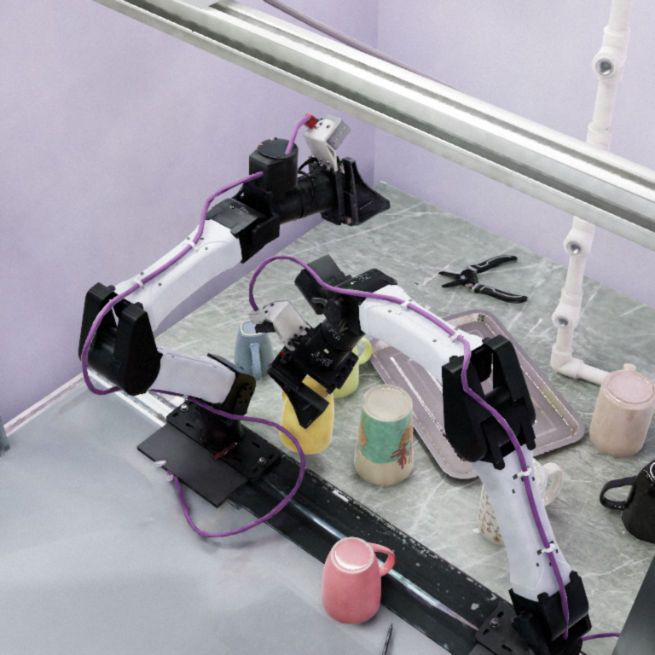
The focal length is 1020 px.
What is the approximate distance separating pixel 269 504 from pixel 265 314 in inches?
11.68

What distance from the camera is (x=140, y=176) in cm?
170.8

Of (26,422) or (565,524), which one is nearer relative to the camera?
(565,524)

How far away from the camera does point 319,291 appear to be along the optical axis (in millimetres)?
1403

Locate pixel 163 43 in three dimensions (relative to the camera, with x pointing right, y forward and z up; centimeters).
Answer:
(-26.2, 162.9, 45.3)

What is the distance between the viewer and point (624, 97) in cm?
171.1

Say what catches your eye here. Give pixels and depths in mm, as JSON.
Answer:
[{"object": "pinkish red mug", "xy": [359, 572], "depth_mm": 1336}, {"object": "pale pink mug", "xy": [633, 409], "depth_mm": 1548}]

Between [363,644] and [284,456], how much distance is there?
0.350 m

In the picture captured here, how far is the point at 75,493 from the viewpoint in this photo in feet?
5.144

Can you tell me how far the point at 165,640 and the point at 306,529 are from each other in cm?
25.9

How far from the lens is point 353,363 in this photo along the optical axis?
151.7 centimetres

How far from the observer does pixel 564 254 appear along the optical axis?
77.82 inches

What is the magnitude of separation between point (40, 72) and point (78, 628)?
79.0cm

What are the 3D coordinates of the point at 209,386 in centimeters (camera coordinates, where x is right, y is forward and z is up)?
(-17.3, 149.3, -8.7)

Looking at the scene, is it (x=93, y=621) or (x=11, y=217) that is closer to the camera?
(x=93, y=621)

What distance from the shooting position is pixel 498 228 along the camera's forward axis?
2056 mm

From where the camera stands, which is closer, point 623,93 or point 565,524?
point 565,524

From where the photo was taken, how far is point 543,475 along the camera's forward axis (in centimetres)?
144.4
